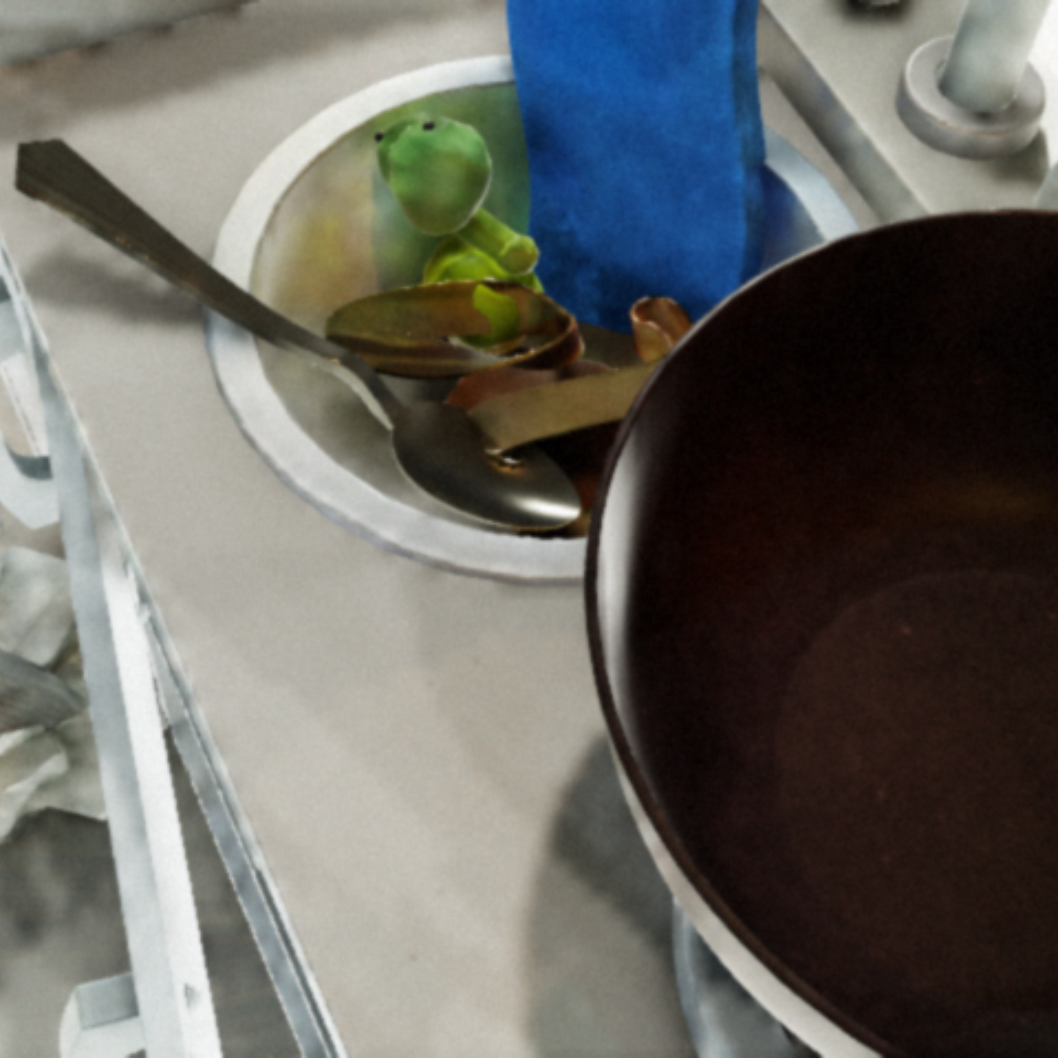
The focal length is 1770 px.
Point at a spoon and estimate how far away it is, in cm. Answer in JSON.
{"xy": [448, 479], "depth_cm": 42.4}
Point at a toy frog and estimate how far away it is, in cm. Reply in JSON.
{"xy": [437, 184], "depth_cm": 44.0}
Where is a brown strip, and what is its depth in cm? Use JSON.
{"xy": [494, 428], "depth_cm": 43.0}
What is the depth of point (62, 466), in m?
0.503
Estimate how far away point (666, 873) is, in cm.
26.7
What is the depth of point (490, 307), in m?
0.454
